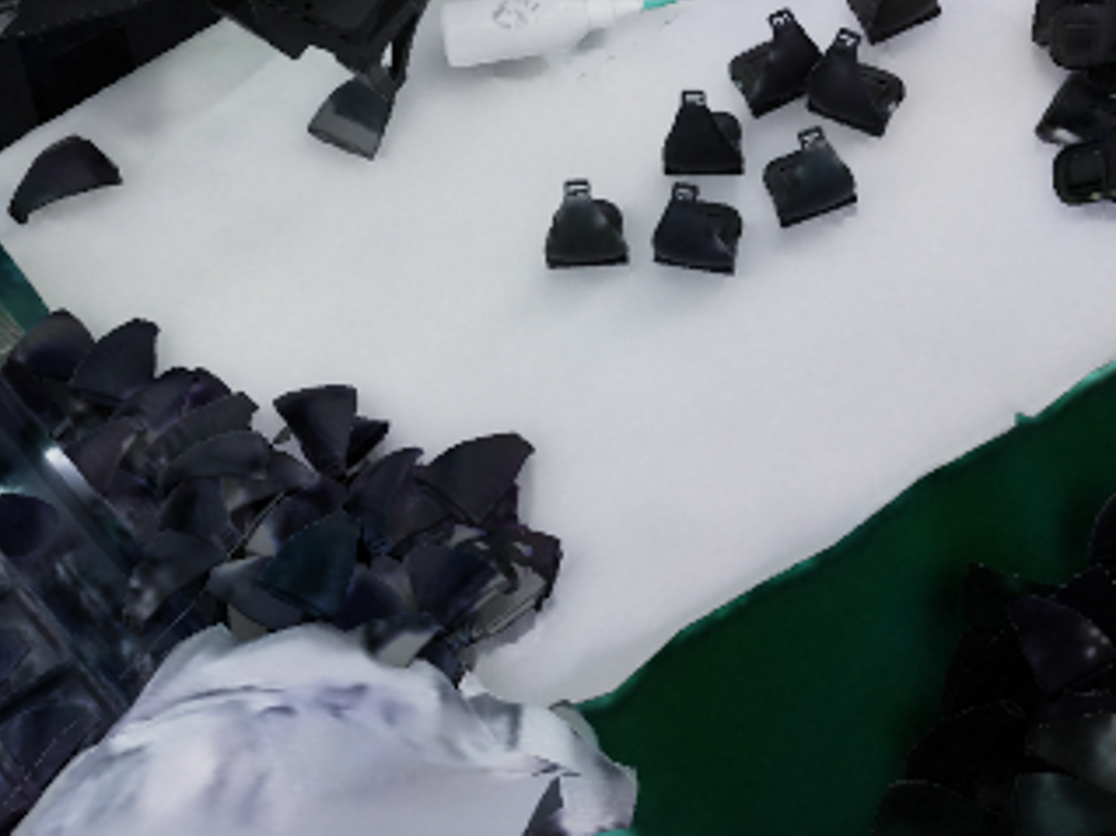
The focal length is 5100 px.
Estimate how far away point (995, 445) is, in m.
2.54
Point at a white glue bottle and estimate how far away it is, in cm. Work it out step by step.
Pixel: (509, 15)
Opposite edges: (444, 35), (587, 13)
Apparent span = √((587 - 444)² + (35 - 13)²) = 145 px
Real span ≈ 7.7 cm
Depth = focal length × real span / apparent span = 5100 × 7.7 / 145 = 270.8 cm
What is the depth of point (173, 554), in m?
2.54
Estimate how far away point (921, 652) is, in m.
2.47
